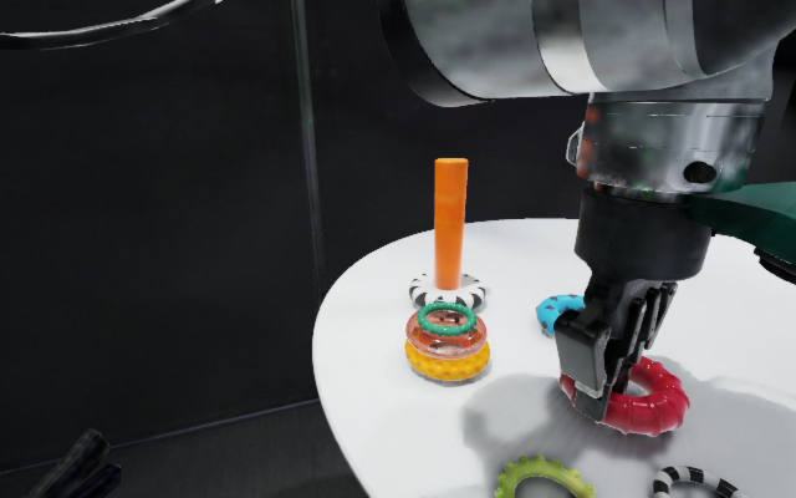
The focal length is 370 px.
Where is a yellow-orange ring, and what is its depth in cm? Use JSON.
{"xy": [419, 359], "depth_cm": 35.9}
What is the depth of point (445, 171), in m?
0.441
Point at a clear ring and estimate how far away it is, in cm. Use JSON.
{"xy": [435, 346], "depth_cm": 34.4}
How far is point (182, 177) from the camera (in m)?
1.338
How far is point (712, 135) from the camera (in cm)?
18.7
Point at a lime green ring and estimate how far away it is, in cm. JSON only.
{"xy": [586, 488], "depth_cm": 24.1}
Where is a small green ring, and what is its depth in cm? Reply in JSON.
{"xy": [421, 318], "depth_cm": 36.8}
